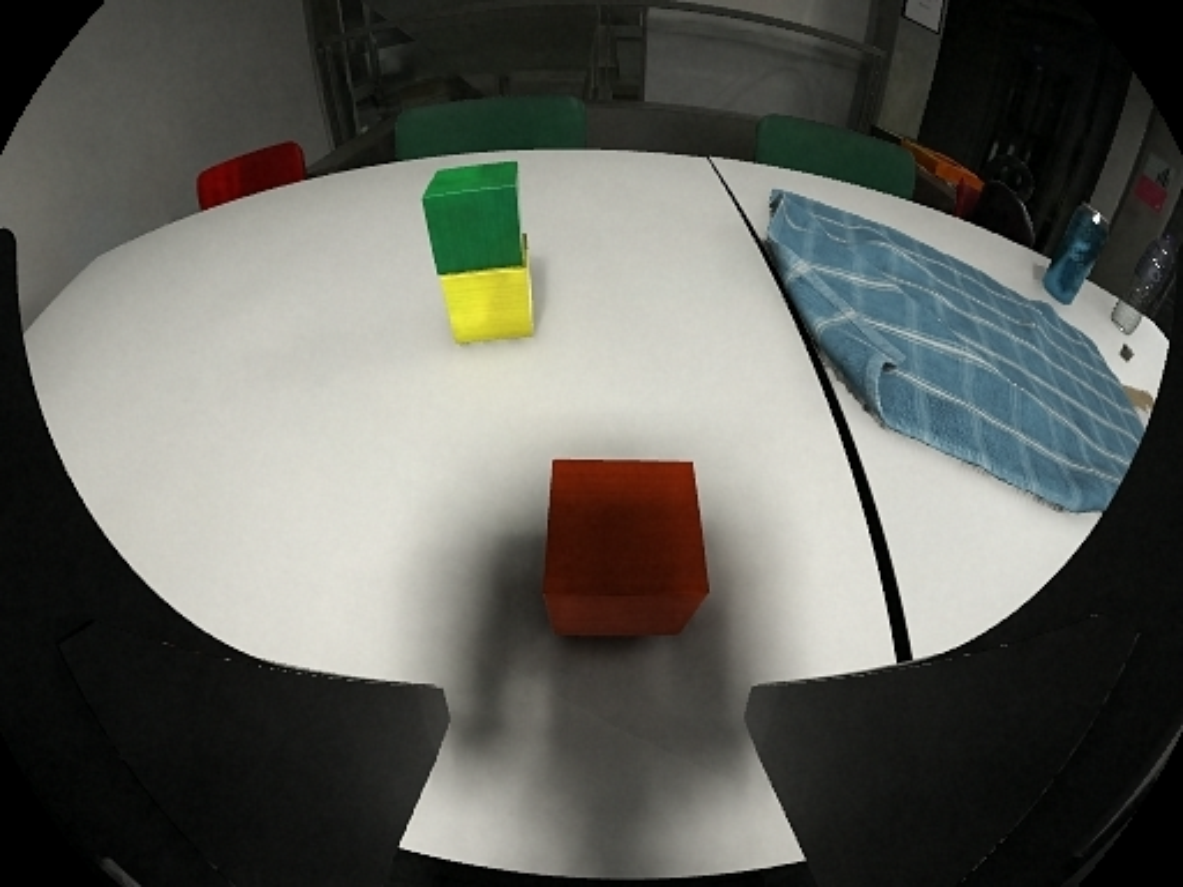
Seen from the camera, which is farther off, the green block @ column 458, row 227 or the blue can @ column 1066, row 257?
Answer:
the blue can
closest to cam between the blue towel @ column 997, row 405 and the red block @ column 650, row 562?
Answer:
the red block
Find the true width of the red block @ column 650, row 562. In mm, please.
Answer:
around 50 millimetres
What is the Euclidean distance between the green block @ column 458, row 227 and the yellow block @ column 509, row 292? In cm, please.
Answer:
around 5.0 centimetres
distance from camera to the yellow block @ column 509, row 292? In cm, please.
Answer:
around 25.2 centimetres
